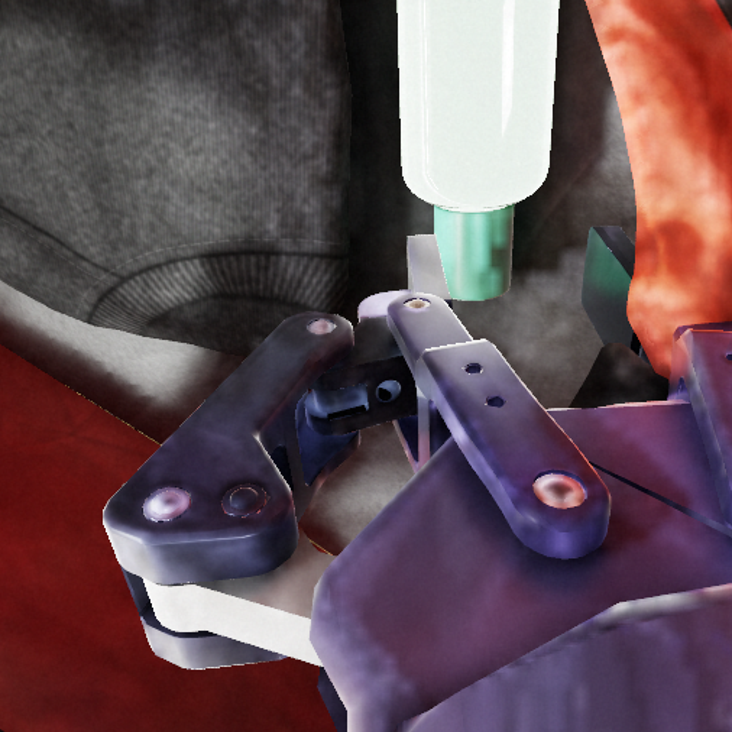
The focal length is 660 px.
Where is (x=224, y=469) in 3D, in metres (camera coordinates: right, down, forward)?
(-0.019, 0.014, 0.089)

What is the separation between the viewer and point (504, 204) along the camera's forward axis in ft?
0.58

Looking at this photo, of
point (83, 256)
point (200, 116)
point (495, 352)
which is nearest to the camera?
point (495, 352)

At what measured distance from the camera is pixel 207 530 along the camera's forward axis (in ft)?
0.26

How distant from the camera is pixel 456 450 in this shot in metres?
0.09

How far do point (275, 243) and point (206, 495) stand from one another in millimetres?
117

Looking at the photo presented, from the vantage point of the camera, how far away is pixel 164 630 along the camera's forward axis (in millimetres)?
90

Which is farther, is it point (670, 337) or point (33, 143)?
point (33, 143)

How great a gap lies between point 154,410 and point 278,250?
10.7cm

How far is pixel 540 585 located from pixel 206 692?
170 millimetres

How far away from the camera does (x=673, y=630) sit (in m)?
0.04

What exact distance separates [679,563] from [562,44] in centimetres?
15.0

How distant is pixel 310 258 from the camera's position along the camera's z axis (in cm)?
19.3

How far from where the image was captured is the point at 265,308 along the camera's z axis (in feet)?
0.66

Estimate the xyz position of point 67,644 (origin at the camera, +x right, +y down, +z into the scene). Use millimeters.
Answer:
(-87, 81, 193)

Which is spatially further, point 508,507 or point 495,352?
point 495,352

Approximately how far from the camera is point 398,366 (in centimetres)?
12.4
